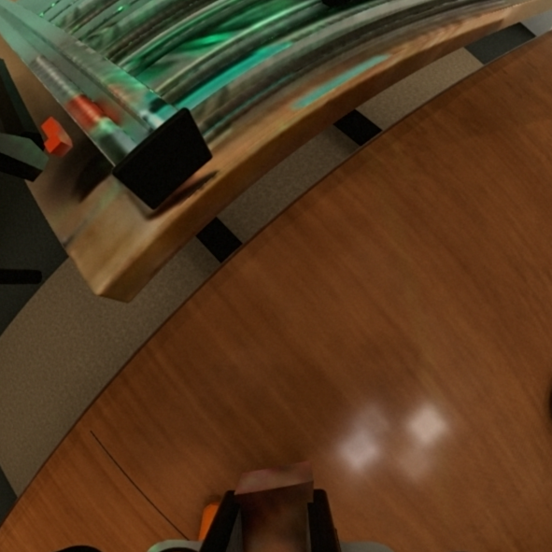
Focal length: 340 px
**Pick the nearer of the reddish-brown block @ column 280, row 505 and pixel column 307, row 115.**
the reddish-brown block @ column 280, row 505

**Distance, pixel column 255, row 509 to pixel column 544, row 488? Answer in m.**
0.149 metres

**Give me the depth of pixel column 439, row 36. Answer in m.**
0.194 metres

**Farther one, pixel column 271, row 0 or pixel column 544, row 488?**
pixel column 271, row 0

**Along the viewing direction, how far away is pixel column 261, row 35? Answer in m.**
0.160 metres

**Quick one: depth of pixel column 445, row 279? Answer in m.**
0.131 metres

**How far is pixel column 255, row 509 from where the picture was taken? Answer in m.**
0.074 metres

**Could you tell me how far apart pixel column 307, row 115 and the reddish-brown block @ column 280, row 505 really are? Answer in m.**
0.197 metres

